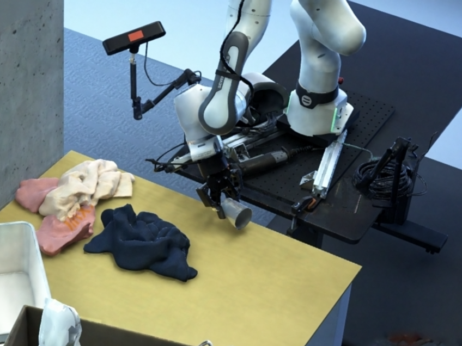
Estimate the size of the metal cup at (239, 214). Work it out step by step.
Physical size ≈ 9.0 cm
Endpoints: (223, 200), (248, 223)
Size in pixels = sqrt((248 - 223)^2 + (223 - 200)^2) = 34 px
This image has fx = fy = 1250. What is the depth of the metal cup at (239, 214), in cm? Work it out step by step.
Depth = focal length * physical size / size in pixels = 1250 * 9.0 / 34 = 330.9 cm
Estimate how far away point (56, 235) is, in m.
3.250
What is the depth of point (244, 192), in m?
3.482
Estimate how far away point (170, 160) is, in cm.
357.6
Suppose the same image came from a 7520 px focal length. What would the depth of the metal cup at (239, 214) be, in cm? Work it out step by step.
Depth = focal length * physical size / size in pixels = 7520 * 9.0 / 34 = 1990.6 cm
